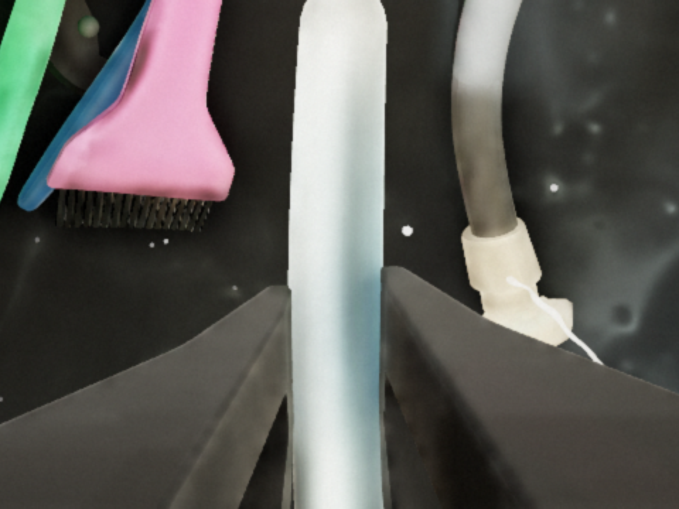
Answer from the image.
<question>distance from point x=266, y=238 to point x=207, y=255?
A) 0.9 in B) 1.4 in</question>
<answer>A</answer>
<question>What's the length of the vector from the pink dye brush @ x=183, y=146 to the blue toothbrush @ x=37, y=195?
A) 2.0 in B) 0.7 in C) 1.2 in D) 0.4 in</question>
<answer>A</answer>
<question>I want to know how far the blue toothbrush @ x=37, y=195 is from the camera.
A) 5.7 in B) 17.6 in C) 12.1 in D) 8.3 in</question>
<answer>C</answer>
